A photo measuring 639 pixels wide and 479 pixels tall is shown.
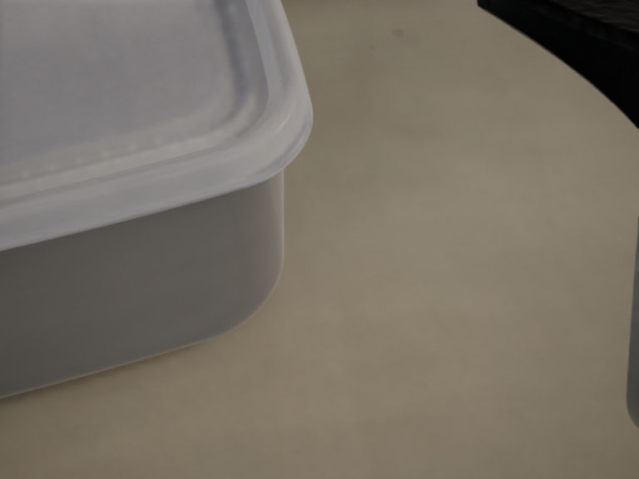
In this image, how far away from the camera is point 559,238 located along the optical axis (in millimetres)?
575

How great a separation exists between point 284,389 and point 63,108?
81 mm

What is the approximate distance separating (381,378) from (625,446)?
5.5cm

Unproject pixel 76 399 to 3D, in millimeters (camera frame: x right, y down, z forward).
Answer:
(-53, 35, 545)

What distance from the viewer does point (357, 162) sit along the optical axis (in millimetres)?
592

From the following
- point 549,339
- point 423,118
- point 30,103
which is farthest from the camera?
point 423,118

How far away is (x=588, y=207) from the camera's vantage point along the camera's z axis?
58.2 centimetres

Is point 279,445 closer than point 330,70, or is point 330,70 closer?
point 279,445

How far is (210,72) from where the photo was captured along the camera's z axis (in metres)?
0.52

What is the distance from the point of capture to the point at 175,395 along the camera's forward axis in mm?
546

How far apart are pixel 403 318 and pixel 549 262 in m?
0.04

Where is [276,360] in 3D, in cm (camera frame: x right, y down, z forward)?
(-0.9, 2.7, 55.2)

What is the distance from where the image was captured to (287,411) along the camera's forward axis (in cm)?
54.2

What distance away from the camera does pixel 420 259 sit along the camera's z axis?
1.875 feet

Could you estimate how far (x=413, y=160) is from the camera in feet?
1.95

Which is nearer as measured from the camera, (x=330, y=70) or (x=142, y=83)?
(x=142, y=83)

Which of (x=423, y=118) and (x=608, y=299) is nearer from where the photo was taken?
(x=608, y=299)

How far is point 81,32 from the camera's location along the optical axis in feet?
1.75

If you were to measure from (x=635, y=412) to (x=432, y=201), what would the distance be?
0.871ft

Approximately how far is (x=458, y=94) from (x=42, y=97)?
5.03 inches

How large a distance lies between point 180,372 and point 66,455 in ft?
0.11

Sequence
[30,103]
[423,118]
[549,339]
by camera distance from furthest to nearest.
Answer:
[423,118] → [549,339] → [30,103]

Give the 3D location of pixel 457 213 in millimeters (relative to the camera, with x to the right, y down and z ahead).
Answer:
(32, -6, 581)
